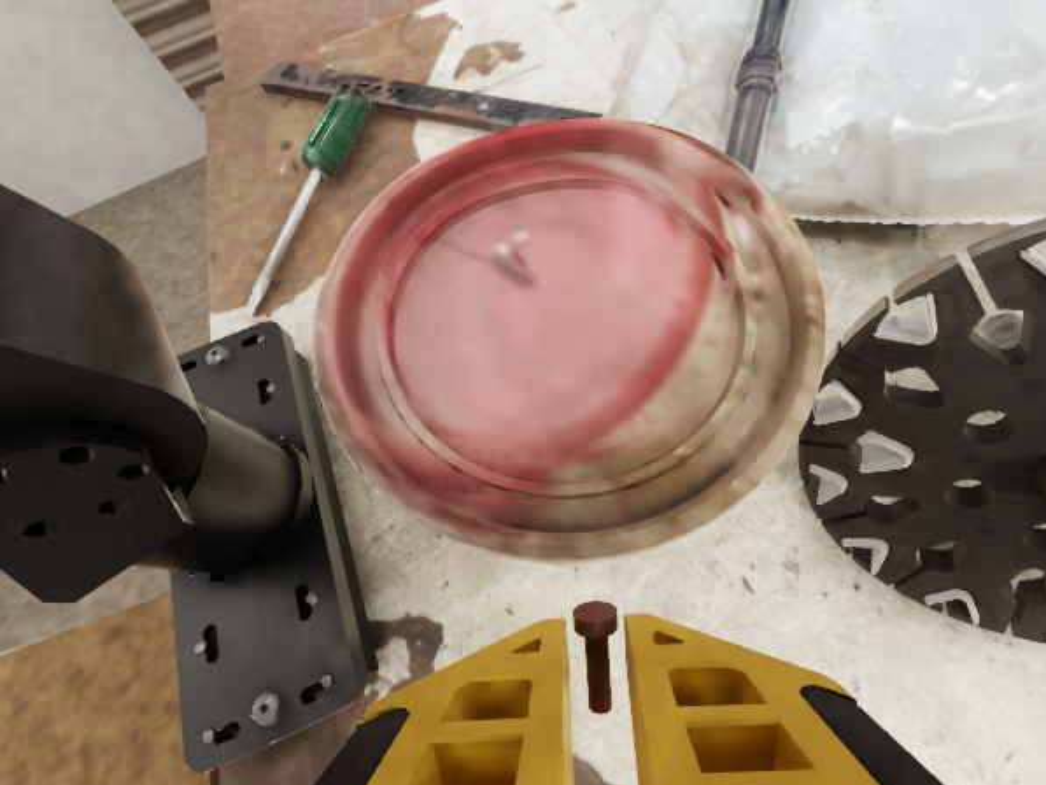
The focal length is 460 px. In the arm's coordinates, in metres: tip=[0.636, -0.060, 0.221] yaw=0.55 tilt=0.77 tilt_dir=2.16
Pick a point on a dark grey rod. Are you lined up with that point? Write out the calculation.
Dark grey rod: pixel (766, 76)
Spot straight below the gripper: (602, 622)
Error right in the picture ≈ 0.103 m
Error up in the picture ≈ 0.251 m
Picture right, in the arm's axes = (cos(yaw), sin(yaw)) = (cos(0.55), sin(0.55)) = (0.853, 0.523)
Picture up, in the arm's axes = (-sin(yaw), cos(yaw)) = (-0.523, 0.853)
Move = error right · picture right + error up · picture up = 0.103 · (0.853, 0.523) + 0.251 · (-0.523, 0.853) = (-0.043, 0.268) m
Goal = tip + move = (0.636, -0.060) + (-0.043, 0.268) = (0.593, 0.208) m
Length of the move = √((-0.043)² + 0.268²) = 0.271 m
Lined up (within 0.02 m)? 0.271 ≥ 0.02, so no
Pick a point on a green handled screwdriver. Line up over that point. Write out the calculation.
Green handled screwdriver: pixel (351, 113)
Spot straight below the gripper: (602, 622)
Error right in the picture ≈ -0.156 m
Error up in the picture ≈ 0.346 m
Picture right, in the arm's axes = (cos(yaw), sin(yaw)) = (cos(0.55), sin(0.55)) = (0.853, 0.523)
Picture up, in the arm's axes = (-sin(yaw), cos(yaw)) = (-0.523, 0.853)
Move = error right · picture right + error up · picture up = -0.156 · (0.853, 0.523) + 0.346 · (-0.523, 0.853) = (-0.314, 0.214) m
Goal = tip + move = (0.636, -0.060) + (-0.314, 0.214) = (0.322, 0.154) m
Length of the move = √((-0.314)² + 0.214²) = 0.380 m
Lined up before moving (within 0.02 m)? 0.380 ≥ 0.02, so no
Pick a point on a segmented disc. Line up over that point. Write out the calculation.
Segmented disc: pixel (913, 433)
Spot straight below the gripper: (602, 622)
Error right in the picture ≈ 0.114 m
Error up in the picture ≈ 0.058 m
Picture right, in the arm's axes = (cos(yaw), sin(yaw)) = (cos(0.55), sin(0.55)) = (0.853, 0.523)
Picture up, in the arm's axes = (-sin(yaw), cos(yaw)) = (-0.523, 0.853)
Move = error right · picture right + error up · picture up = 0.114 · (0.853, 0.523) + 0.058 · (-0.523, 0.853) = (0.067, 0.109) m
Goal = tip + move = (0.636, -0.060) + (0.067, 0.109) = (0.703, 0.049) m
Length of the move = √(0.067² + 0.109²) = 0.128 m
Lined up before moving (within 0.02 m)? 0.128 ≥ 0.02, so no
